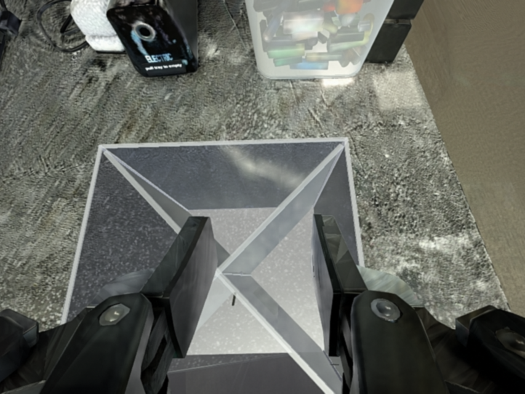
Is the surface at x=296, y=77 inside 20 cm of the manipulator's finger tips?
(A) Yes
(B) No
B
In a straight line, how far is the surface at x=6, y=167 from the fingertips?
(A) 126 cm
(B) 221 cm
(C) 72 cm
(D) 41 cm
D
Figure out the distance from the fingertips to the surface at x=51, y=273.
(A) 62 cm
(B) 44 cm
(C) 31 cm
C
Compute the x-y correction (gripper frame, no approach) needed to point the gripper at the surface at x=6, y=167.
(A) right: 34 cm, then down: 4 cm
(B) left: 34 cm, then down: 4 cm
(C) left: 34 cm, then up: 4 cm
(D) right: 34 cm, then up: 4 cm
B
